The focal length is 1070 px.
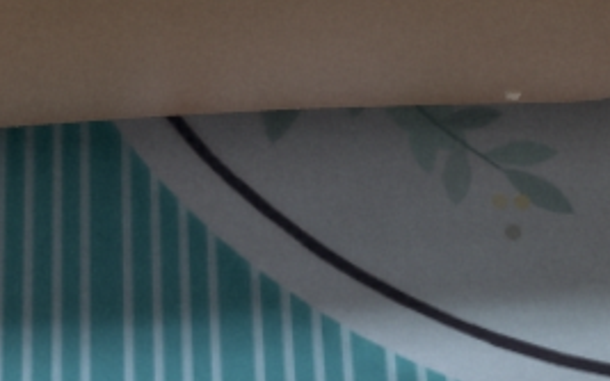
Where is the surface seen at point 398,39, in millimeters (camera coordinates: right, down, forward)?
(11, -18, 125)

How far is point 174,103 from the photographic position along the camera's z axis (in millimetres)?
143

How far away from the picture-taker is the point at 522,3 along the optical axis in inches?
4.62

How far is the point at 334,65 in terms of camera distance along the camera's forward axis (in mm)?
132

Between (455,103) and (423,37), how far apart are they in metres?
0.03

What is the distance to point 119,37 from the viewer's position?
0.12 m

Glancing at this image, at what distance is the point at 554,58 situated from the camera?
0.440 feet

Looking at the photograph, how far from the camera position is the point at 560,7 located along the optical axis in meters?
0.12

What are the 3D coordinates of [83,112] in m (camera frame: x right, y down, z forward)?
(-0.030, -0.010, 0.143)

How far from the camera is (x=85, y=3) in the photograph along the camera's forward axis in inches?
4.30

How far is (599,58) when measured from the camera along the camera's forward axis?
135 millimetres

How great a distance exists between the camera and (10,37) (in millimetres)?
116

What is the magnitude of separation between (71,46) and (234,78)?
0.89 inches

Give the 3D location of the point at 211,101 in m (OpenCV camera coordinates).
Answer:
(-0.013, -0.012, 0.143)
